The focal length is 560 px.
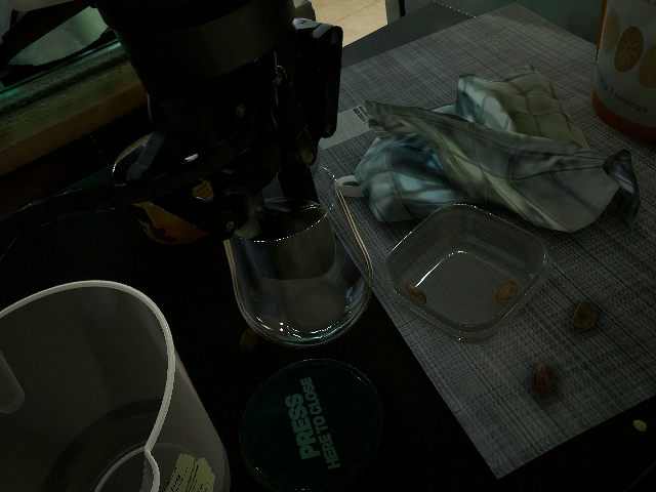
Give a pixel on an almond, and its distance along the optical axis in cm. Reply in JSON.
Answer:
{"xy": [539, 375], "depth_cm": 32.2}

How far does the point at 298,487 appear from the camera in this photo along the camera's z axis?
1.008 feet

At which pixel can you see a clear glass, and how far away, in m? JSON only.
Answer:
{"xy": [317, 268], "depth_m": 0.308}

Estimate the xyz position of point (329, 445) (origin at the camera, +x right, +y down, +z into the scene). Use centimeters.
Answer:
(0.1, 11.4, 32.0)

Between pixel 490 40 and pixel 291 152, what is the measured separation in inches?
15.39

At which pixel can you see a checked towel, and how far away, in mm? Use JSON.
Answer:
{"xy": [490, 120], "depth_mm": 441}

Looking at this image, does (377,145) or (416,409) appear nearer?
(416,409)

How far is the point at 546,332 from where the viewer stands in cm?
35.0

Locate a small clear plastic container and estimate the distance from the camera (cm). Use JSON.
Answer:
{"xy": [468, 267], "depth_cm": 39.3}

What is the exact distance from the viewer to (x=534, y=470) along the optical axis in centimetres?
29.7

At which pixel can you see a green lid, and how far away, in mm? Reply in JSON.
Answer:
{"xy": [281, 425], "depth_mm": 334}

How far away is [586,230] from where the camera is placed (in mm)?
399

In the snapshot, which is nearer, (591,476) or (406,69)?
(591,476)

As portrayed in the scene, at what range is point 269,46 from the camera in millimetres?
219

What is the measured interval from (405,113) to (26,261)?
1.150 ft

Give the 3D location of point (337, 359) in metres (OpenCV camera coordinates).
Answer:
(0.006, 0.074, 0.366)

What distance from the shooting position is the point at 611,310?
351mm

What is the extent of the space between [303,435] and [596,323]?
7.55 inches

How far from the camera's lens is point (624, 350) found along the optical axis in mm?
332

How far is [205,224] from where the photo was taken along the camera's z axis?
26.0cm

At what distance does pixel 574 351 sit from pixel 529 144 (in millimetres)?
133

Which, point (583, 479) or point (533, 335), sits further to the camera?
point (533, 335)
